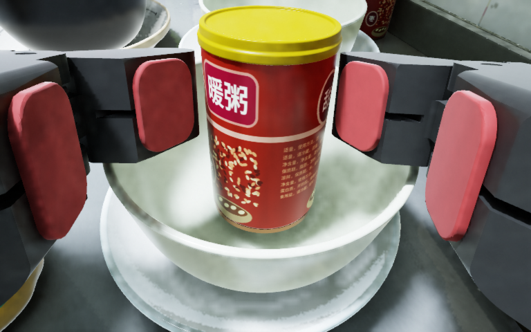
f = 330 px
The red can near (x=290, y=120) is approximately 2 in in width.
